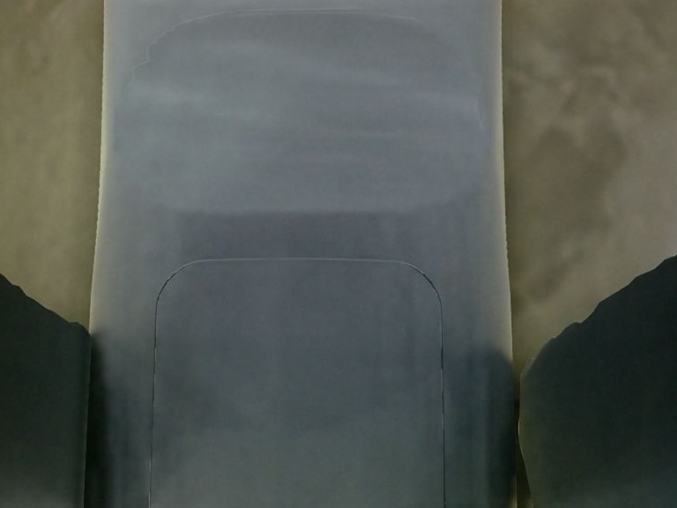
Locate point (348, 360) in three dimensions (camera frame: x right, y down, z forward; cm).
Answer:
(0.1, 1.0, 8.7)

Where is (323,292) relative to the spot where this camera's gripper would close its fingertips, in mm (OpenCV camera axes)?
(3, -5, -13)

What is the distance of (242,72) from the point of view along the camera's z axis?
94 millimetres

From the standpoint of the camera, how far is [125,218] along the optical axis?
92 mm

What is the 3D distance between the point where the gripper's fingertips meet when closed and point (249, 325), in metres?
0.01

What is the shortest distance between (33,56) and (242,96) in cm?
3.8

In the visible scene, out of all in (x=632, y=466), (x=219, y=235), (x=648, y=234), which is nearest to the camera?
(x=632, y=466)

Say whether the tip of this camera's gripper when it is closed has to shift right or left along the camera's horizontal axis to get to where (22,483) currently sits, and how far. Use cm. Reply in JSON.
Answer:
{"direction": "left", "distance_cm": 2.2}

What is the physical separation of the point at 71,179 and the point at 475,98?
51 millimetres

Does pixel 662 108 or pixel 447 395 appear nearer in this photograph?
pixel 447 395

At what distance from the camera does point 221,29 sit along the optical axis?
9.2 cm

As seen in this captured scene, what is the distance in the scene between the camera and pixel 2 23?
117mm

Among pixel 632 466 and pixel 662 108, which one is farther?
pixel 662 108

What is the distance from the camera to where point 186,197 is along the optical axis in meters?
0.09

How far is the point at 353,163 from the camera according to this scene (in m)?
0.09

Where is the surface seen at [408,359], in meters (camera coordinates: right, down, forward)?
(0.007, 0.010, 0.088)

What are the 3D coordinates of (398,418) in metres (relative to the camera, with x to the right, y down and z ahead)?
(0.006, 0.015, 0.087)

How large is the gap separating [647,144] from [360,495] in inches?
2.35

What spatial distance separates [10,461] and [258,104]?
42 millimetres

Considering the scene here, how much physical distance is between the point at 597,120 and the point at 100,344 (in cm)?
6.6

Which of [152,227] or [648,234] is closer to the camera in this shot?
[152,227]

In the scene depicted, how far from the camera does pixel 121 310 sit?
9.1 centimetres

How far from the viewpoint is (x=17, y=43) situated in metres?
0.12

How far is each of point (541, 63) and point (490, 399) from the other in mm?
47

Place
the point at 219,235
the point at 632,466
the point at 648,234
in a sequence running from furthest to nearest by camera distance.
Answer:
the point at 648,234, the point at 219,235, the point at 632,466

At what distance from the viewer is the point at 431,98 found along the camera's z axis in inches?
3.74
